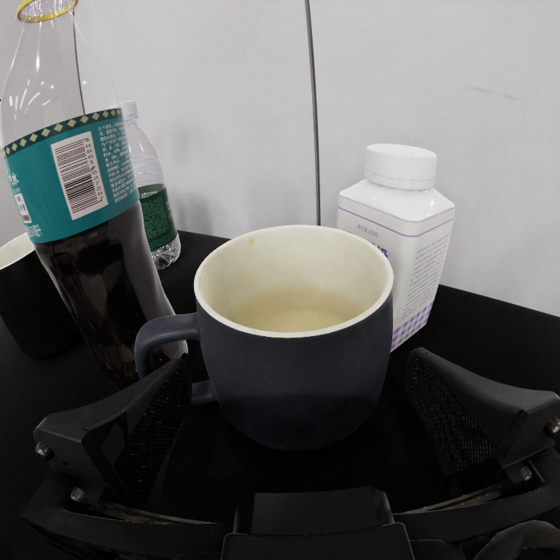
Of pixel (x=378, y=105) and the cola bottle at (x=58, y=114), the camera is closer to the cola bottle at (x=58, y=114).
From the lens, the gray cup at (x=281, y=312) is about 18 cm away.
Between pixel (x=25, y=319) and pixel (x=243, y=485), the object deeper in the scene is pixel (x=25, y=319).
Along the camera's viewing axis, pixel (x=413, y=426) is 14 cm out.
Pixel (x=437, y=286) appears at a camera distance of 18 cm.
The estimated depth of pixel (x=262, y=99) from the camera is 23 cm.
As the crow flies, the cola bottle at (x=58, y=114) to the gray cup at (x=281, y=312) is 16 cm.
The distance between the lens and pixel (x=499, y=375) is 15 cm.
